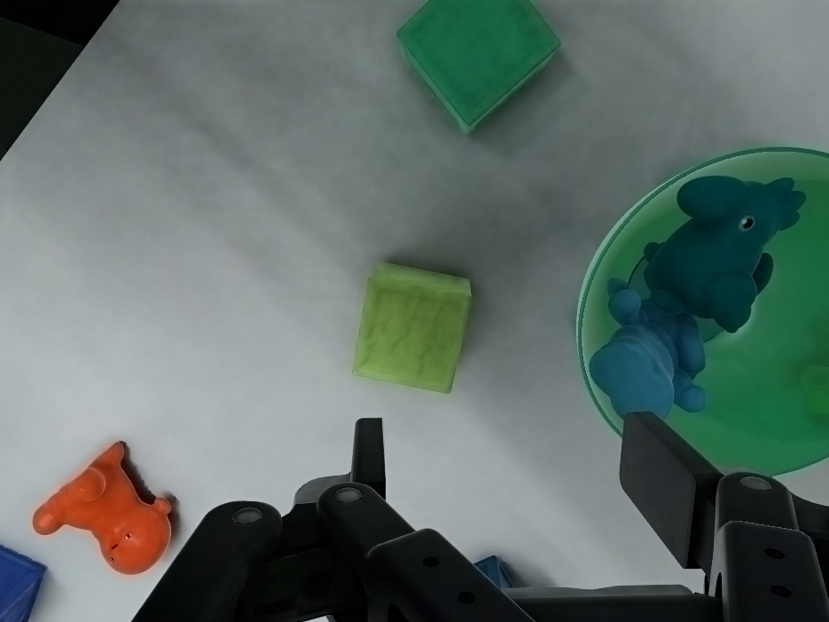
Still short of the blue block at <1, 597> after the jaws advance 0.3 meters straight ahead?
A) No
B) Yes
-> A
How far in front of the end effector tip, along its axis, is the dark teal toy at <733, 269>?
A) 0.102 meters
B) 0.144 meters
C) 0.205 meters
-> B
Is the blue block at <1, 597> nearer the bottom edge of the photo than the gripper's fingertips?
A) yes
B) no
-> A
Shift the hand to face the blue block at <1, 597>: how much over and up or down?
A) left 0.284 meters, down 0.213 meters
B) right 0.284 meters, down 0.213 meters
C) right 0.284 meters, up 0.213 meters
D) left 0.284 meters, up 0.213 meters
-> A
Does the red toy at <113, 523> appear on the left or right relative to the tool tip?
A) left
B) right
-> A
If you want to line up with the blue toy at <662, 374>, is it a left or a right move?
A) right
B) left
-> A
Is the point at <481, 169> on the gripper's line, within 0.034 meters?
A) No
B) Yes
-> A
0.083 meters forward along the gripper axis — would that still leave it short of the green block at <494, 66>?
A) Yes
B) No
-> A
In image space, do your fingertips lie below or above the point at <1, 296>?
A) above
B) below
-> B
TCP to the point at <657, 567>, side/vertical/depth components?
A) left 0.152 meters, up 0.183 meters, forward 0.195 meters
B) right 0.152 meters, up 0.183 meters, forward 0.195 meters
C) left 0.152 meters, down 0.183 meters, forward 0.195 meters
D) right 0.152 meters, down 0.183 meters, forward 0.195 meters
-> D
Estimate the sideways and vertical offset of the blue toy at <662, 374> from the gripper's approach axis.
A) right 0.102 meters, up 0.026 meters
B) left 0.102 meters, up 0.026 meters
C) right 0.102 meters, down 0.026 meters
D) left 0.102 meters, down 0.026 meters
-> C
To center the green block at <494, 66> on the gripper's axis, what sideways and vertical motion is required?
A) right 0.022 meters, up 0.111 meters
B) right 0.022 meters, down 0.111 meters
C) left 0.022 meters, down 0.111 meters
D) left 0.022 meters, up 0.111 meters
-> A
